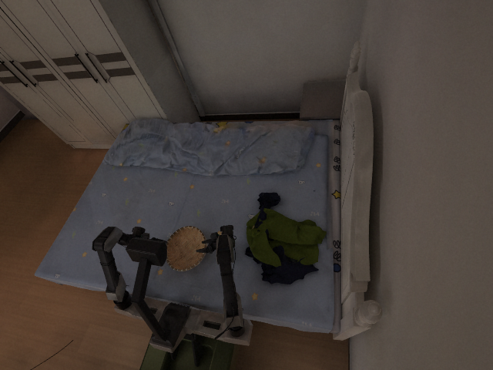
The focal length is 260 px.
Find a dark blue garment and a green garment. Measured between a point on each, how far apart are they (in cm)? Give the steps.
Dark blue garment: pixel (291, 269), depth ≈ 141.6 cm
Green garment: pixel (303, 240), depth ≈ 150.1 cm
Gap across the image ≈ 16.3 cm
Depth gap = 150.1 − 141.6 = 8.5 cm
Straight-line distance = √(gap across the image² + depth gap²) = √(16.3² + 8.5²) = 18.4 cm
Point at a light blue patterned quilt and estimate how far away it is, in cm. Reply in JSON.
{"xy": [191, 155], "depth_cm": 208.0}
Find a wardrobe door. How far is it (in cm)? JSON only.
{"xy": [38, 18], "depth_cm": 177.8}
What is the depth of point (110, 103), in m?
2.365
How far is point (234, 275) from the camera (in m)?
1.497
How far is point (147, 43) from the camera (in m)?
2.056
